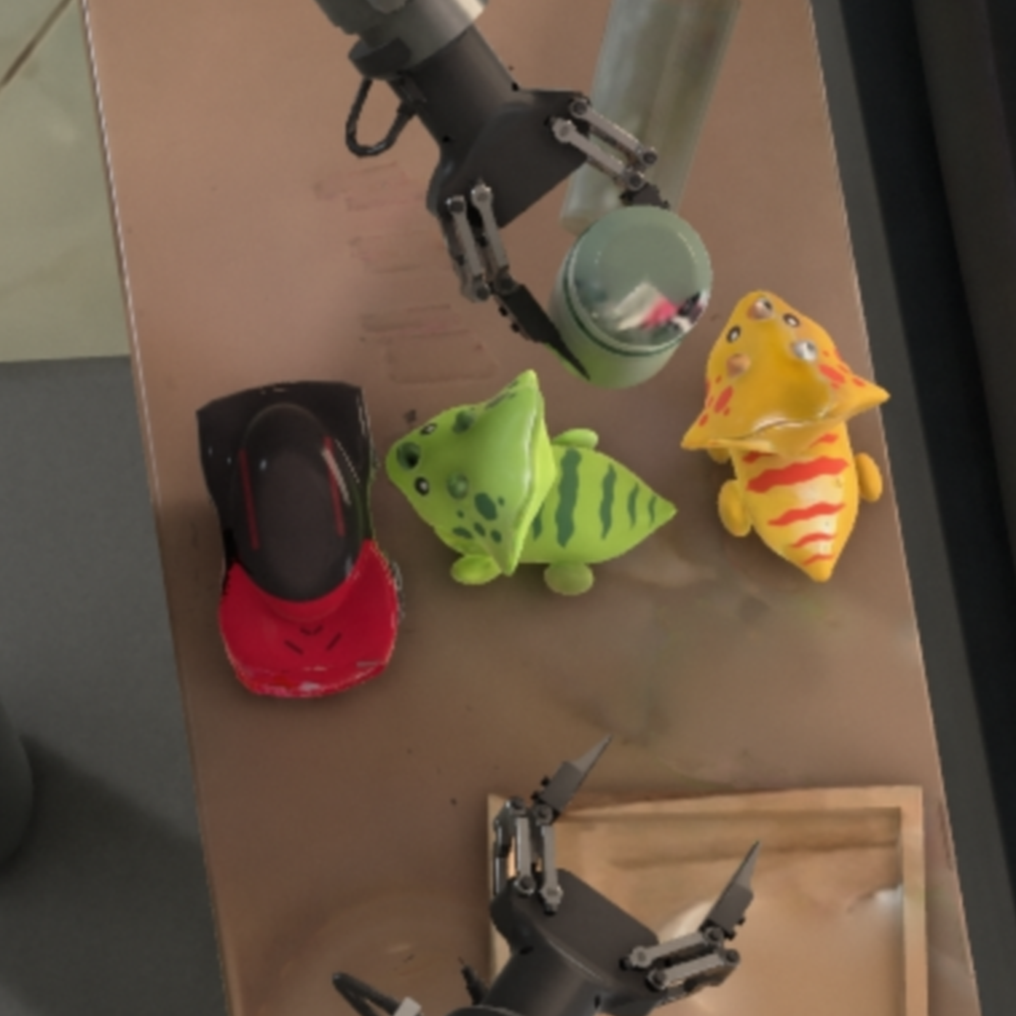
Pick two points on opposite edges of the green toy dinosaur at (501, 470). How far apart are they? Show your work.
True size ≈ 11.8 cm
Opposite edges: (450, 410), (592, 575)
Size in pixels = √((592 - 450)² + (575 - 410)²) = 218 px
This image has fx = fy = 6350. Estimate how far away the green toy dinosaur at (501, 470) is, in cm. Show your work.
Distance = focal length × true size / size in pixels = 6350 × 11.8 / 218 = 343.7 cm
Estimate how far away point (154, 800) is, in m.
4.02
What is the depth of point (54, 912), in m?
4.01
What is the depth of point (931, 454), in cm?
365.7
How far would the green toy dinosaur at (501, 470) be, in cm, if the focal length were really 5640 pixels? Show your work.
Distance = focal length × true size / size in pixels = 5640 × 11.8 / 218 = 305.3 cm
